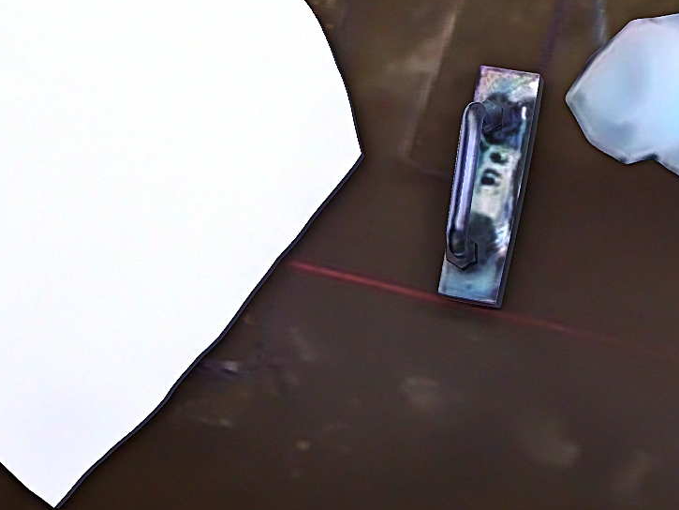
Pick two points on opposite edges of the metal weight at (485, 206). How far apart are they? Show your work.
Physical size ≈ 19.4 cm
Opposite edges: (469, 303), (508, 69)
Size in the image = √((508 - 469)² + (303 - 69)²) = 237 px
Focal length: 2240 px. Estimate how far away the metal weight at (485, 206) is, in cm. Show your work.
Depth = focal length · physical size / size in the image = 2240 · 19.4 / 237 = 183.4 cm
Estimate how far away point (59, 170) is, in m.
1.910
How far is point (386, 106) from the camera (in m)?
1.865
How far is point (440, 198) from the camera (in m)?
1.838
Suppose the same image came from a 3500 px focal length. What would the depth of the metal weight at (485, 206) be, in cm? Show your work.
Depth = focal length · physical size / size in the image = 3500 · 19.4 / 237 = 286.5 cm
